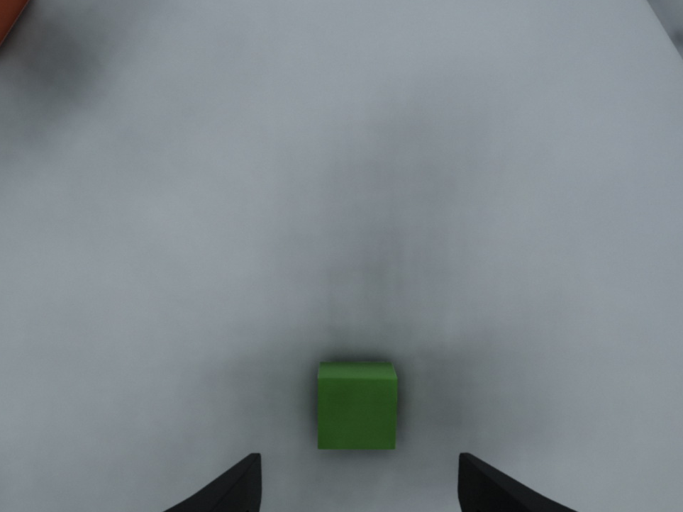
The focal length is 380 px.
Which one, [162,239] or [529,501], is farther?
[162,239]

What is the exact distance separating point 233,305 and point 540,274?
0.121 m

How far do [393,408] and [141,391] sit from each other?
101mm

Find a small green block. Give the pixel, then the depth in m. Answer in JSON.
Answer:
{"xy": [362, 397], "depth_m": 0.138}

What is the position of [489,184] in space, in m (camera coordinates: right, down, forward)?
(0.056, -0.027, 0.143)

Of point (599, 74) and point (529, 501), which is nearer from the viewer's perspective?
point (529, 501)

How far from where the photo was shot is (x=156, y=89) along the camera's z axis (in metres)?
0.137

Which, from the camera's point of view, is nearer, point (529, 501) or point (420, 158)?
point (529, 501)

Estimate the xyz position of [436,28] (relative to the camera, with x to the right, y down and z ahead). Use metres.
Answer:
(0.034, -0.082, 0.134)

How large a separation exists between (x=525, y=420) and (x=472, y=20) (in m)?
0.157

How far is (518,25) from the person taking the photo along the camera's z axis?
135 millimetres

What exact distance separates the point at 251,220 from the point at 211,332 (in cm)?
4.7

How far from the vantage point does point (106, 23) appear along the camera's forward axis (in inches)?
5.24

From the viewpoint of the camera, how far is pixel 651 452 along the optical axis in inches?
6.28

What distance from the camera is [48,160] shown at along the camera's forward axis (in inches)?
5.51

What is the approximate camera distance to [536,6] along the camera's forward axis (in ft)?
0.438

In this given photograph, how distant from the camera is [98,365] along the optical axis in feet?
0.498

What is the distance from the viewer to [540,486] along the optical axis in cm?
16.1
